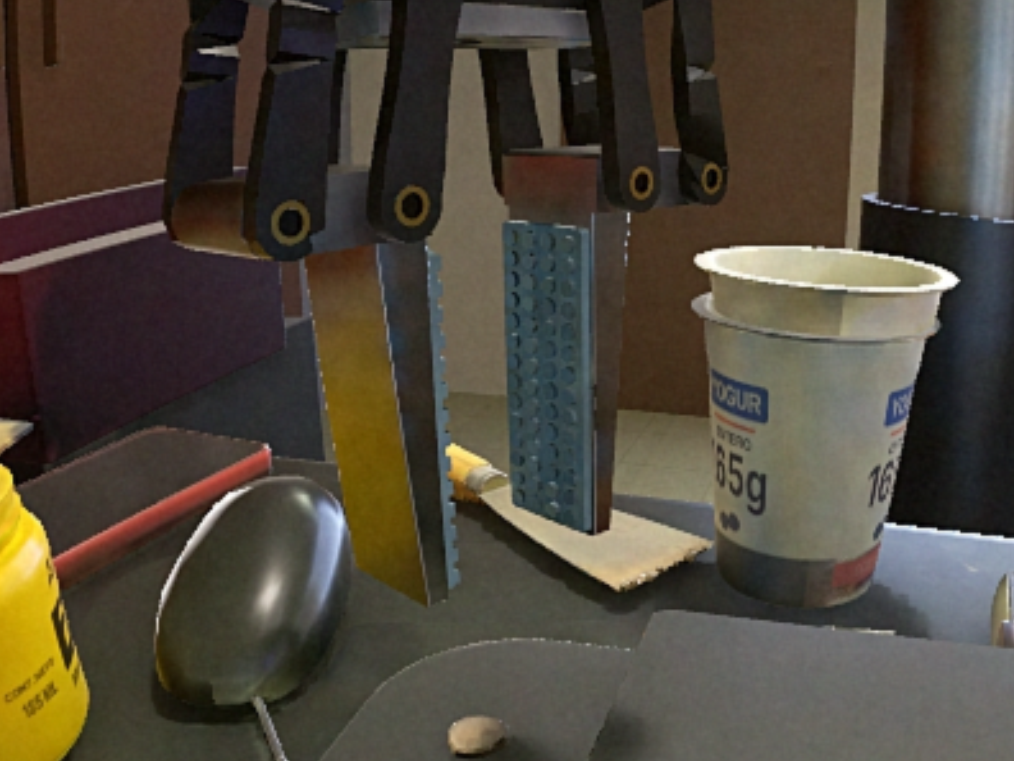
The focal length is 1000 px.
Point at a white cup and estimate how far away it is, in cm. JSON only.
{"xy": [830, 295], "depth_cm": 25.7}
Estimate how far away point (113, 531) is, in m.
0.329
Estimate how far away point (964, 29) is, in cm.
50.7
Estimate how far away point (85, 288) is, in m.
0.955
